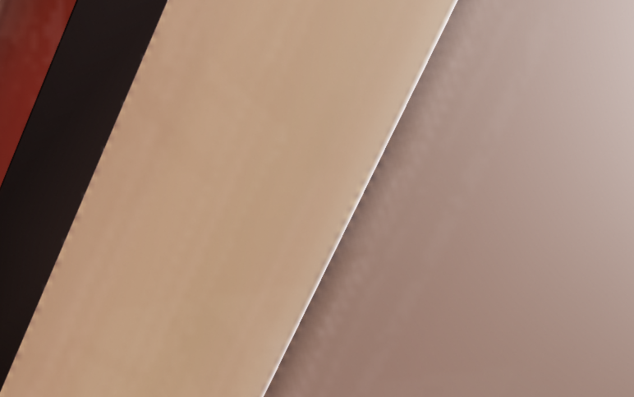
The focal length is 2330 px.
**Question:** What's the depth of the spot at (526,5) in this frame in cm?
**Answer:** around 70 cm

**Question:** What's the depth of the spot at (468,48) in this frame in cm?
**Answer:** around 71 cm

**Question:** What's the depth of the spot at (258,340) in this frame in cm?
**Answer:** around 75 cm

